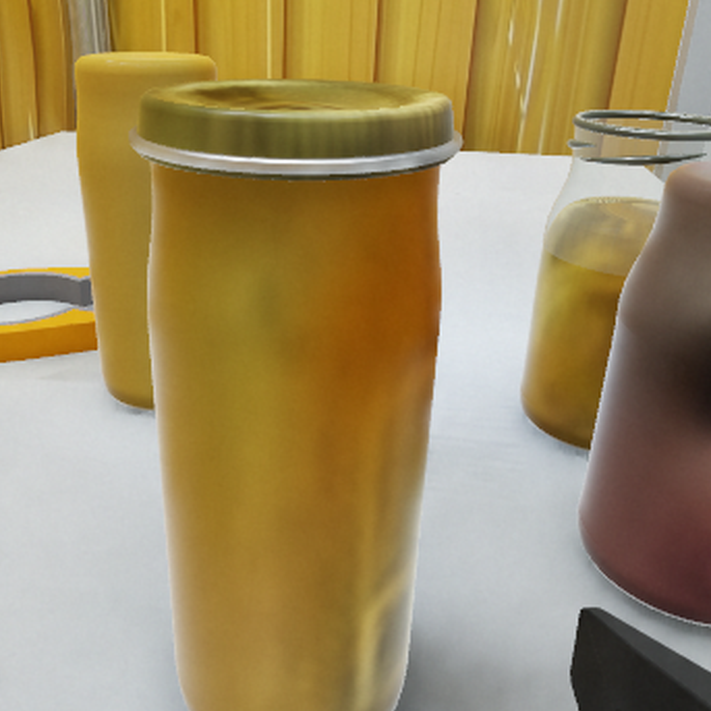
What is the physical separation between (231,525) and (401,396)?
0.039 m

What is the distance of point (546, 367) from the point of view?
0.928ft

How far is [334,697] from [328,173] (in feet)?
0.357

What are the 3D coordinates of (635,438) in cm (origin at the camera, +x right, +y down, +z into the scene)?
(7.5, 2.2, 20.0)

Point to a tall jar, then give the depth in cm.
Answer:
(262, 365), 11.6 cm

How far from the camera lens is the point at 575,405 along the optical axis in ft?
0.911

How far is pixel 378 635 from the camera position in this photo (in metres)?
0.152

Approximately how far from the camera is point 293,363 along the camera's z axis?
116mm

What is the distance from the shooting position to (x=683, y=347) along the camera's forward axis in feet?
0.594

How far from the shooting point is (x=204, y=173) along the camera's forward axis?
0.344ft

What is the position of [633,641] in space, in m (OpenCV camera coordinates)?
(0.036, 0.037, 0.099)

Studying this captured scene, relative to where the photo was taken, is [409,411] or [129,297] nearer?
[409,411]

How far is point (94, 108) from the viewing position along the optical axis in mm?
245

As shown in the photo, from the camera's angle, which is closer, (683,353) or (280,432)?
(280,432)

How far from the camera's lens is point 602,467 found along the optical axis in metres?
0.216

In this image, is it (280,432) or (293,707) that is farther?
(293,707)

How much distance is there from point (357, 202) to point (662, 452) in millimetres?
126

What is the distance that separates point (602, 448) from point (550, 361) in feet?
0.227
